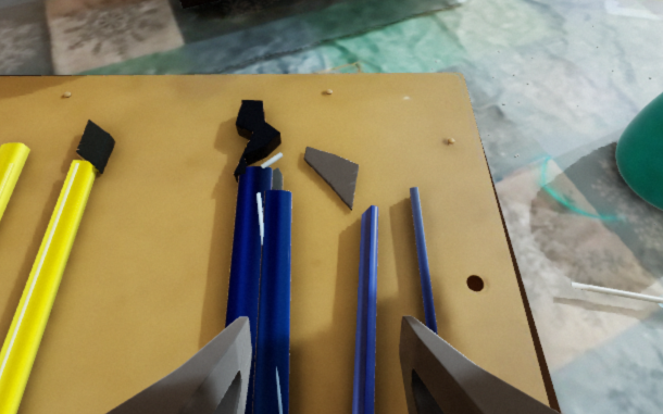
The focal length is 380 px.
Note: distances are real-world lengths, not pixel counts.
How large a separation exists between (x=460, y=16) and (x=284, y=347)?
29.8 centimetres

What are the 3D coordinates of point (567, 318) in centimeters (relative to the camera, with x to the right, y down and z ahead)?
(12.2, 5.8, 19.9)

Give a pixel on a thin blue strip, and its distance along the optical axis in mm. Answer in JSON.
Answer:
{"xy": [364, 384], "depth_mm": 150}

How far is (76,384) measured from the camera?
15.8cm

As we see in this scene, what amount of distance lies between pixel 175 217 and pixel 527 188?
0.679 ft

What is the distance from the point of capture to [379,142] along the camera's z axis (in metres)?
0.224

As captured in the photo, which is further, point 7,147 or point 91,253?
point 7,147

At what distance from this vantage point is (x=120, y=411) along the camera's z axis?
0.061m

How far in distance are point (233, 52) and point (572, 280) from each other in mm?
271

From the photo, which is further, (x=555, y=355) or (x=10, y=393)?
(x=555, y=355)

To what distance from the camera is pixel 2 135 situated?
8.69 inches

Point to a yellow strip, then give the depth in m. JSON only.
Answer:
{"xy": [3, 168], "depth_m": 0.200}

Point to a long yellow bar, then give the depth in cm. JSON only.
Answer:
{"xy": [27, 343], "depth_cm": 15.8}

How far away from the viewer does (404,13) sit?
0.319 m

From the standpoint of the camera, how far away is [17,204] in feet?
0.652

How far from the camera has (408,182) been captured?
211 mm

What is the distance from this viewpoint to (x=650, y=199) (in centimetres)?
22.7

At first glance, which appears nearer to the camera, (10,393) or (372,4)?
(10,393)

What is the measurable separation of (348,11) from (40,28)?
24.5 centimetres

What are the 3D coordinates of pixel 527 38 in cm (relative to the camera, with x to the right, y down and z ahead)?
(15.7, -13.5, 30.8)
